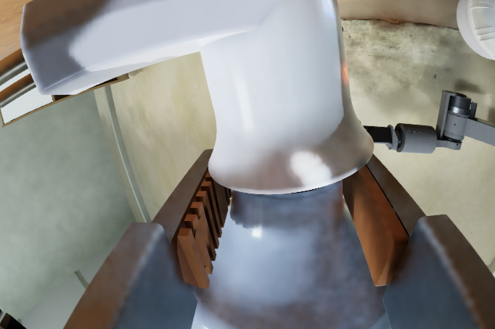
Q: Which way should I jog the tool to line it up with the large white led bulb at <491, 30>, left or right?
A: right
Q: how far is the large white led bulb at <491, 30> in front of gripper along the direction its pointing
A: 12.0 cm
